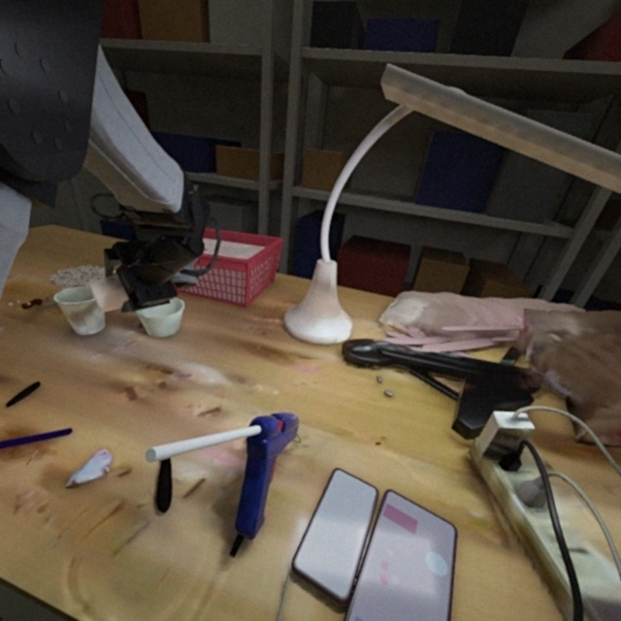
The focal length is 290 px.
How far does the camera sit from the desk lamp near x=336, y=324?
about 598 millimeters

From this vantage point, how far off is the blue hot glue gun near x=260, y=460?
about 281 millimeters

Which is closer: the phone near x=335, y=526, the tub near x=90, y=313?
the phone

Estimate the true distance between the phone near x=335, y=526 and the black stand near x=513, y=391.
about 351 millimeters

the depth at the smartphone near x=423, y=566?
about 273 millimeters

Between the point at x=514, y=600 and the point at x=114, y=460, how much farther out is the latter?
about 73 millimeters

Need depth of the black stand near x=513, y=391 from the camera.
about 460 millimeters

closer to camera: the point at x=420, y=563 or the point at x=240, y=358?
the point at x=420, y=563

